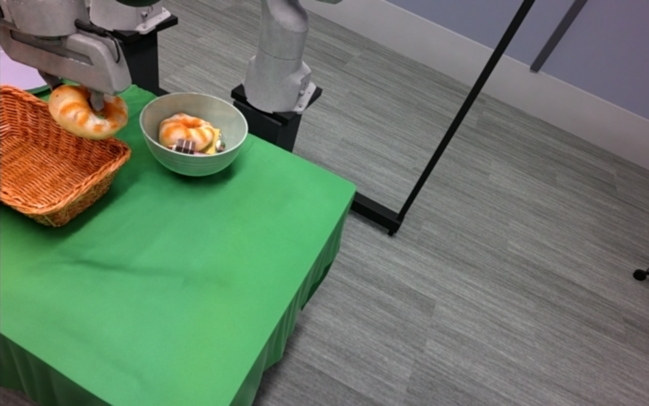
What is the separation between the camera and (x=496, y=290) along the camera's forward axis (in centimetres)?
178.3

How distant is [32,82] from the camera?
87.8cm

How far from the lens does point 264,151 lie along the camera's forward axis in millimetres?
932

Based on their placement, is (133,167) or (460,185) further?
(460,185)

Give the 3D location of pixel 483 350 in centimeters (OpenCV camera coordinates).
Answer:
(61.0, 56.7, 155.1)

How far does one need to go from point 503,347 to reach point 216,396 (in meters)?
1.369

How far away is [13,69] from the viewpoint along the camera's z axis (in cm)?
89.2

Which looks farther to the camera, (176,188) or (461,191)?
(461,191)

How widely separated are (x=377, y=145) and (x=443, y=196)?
465 mm

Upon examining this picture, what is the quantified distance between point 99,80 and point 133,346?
37.8 centimetres

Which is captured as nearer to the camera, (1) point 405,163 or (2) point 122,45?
(2) point 122,45

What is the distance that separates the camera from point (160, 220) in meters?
0.731

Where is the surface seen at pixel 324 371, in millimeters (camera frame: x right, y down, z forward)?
(-1, 558, 1337)

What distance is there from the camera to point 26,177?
2.326 feet

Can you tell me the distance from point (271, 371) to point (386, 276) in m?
0.618

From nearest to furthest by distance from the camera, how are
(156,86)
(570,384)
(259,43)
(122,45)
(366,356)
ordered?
1. (259,43)
2. (122,45)
3. (156,86)
4. (366,356)
5. (570,384)

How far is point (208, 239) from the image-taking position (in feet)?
2.388

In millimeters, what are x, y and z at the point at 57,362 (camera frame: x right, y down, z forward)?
(-355, 211, 536)

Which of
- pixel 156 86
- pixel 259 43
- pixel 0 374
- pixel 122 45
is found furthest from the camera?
pixel 156 86

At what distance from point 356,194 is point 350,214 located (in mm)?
114

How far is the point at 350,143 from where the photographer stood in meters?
2.245

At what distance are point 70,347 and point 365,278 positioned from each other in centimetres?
120.9

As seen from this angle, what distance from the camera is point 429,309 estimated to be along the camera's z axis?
161.7 cm
